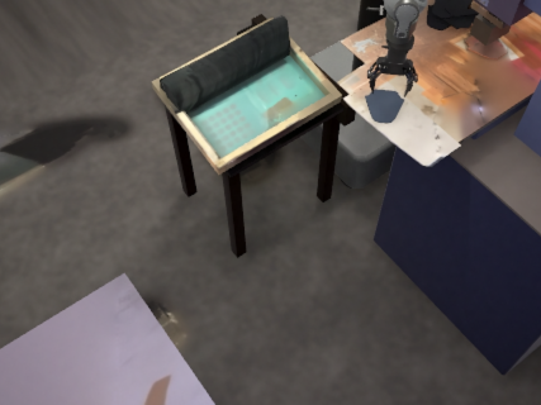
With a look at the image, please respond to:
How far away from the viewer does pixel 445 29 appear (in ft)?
6.614

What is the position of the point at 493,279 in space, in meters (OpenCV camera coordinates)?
(0.705, 0.242, 2.054)

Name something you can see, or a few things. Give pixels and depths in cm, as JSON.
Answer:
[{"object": "dark roll", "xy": [172, 85], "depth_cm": 204.5}]

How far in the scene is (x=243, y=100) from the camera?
2153 millimetres

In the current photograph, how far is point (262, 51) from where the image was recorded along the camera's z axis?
84.57 inches

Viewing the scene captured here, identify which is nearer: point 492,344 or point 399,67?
point 399,67

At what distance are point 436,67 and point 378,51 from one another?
0.181 m

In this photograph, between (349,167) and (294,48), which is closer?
(294,48)

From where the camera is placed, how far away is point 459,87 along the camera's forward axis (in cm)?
188.3

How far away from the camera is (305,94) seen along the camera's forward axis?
217.5cm

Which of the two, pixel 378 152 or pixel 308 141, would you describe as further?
pixel 308 141

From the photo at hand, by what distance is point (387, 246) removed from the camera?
2564 millimetres

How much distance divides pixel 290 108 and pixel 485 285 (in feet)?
2.824

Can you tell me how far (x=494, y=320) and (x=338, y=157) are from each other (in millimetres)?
882

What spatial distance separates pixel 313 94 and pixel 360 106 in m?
0.354

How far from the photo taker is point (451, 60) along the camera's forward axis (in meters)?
1.944

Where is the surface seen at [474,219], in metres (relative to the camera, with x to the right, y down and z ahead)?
(0.619, 0.052, 1.971)

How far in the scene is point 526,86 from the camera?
1.883 metres
